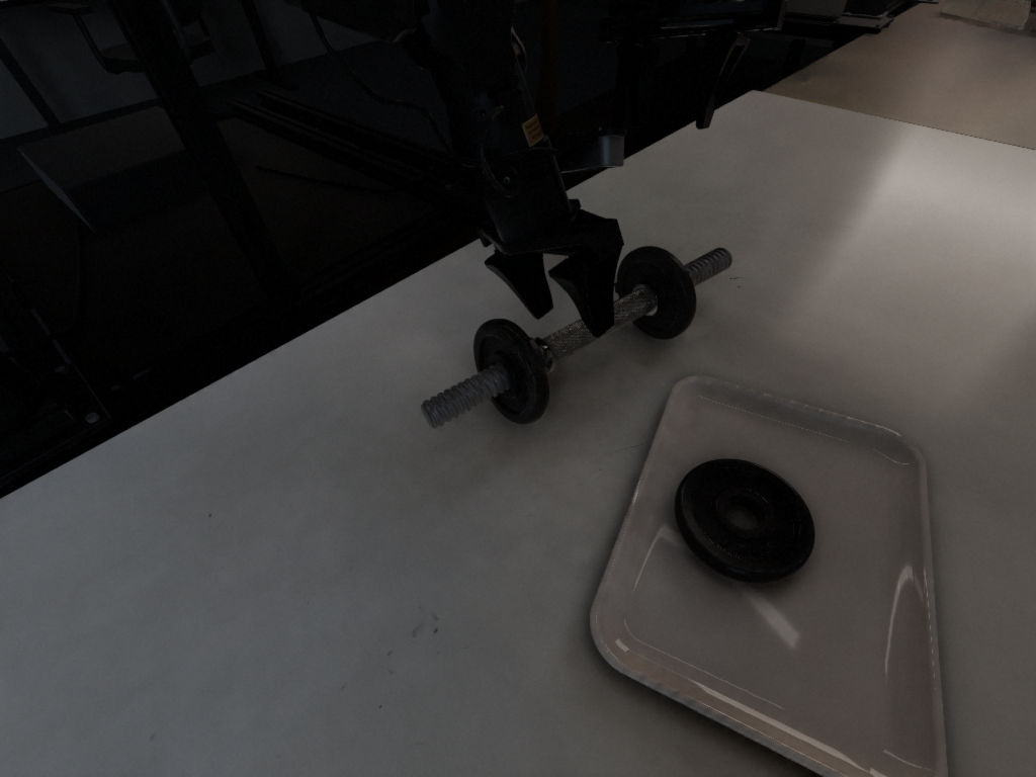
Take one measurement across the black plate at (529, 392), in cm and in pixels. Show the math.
Real span ≈ 9.0 cm
Opposite edges: (490, 319), (536, 421)
Apparent span = √((536 − 490)² + (421 − 319)²) = 112 px
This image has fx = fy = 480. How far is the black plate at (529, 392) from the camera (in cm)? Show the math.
Distance from the camera = focal length × real span / apparent span = 480 × 9.0 / 112 = 38.6 cm
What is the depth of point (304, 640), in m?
0.316
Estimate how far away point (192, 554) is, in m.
0.360
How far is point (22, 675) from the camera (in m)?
0.310
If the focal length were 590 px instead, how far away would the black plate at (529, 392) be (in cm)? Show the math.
Distance from the camera = focal length × real span / apparent span = 590 × 9.0 / 112 = 47.4 cm
